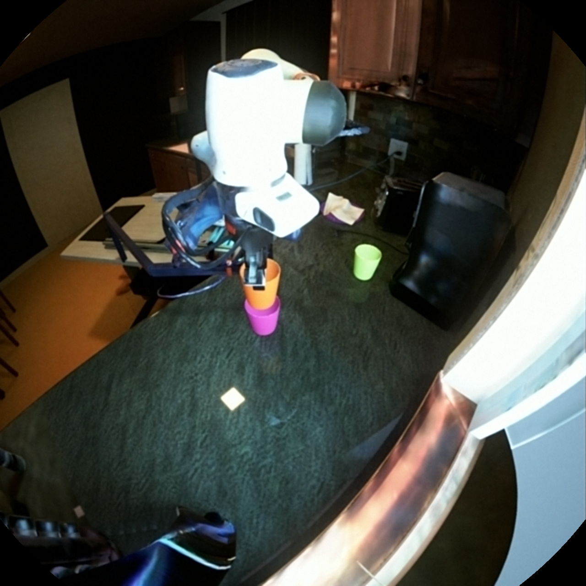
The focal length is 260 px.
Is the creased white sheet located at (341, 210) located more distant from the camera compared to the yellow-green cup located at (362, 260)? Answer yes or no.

Yes

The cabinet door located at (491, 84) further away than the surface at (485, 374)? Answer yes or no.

Yes

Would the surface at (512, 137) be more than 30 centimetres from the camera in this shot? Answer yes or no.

Yes

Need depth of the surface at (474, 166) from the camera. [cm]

90.3

